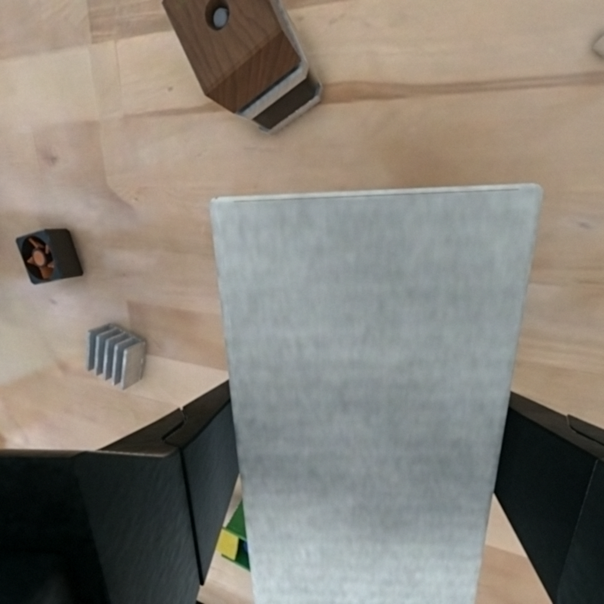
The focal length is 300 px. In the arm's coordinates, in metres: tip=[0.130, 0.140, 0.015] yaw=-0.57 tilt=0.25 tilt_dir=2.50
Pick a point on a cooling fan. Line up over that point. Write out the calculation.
Cooling fan: pixel (49, 253)
Where the gripper would land: (357, 363)
Gap right in the image ~ -0.268 m
Gap up in the image ~ 0.036 m
Image right, in the arm's axes = (cos(yaw), sin(yaw)) = (cos(-0.57), sin(-0.57)) = (0.842, -0.540)
Image up, in the arm's axes = (-sin(yaw), cos(yaw)) = (0.540, 0.842)
Move = gap right * image right + gap up * image up = -0.268 * (0.842, -0.540) + 0.036 * (0.540, 0.842) = (-0.206, 0.175) m
Target = tip + move = (0.130, 0.140) + (-0.206, 0.175) = (-0.076, 0.315) m
Distance to move = sqrt((-0.206)**2 + 0.175**2) = 0.270 m
Already lined up (within 0.02 m)? 0.270 >= 0.02, so no
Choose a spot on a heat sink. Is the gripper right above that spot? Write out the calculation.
Heat sink: pixel (128, 356)
Where the gripper would land: (357, 363)
Gap right in the image ~ -0.196 m
Gap up in the image ~ -0.047 m (as if seen from straight overhead; perspective puts the point's pixel above the landing spot)
Image right, in the arm's axes = (cos(yaw), sin(yaw)) = (cos(-0.57), sin(-0.57)) = (0.842, -0.540)
Image up, in the arm's axes = (-sin(yaw), cos(yaw)) = (0.540, 0.842)
Move = gap right * image right + gap up * image up = -0.196 * (0.842, -0.540) + (-0.047) * (0.540, 0.842) = (-0.190, 0.066) m
Target = tip + move = (0.130, 0.140) + (-0.190, 0.066) = (-0.060, 0.206) m
Distance to move = sqrt((-0.190)**2 + 0.066**2) = 0.201 m
Lined up (within 0.02 m)? 0.201 >= 0.02, so no
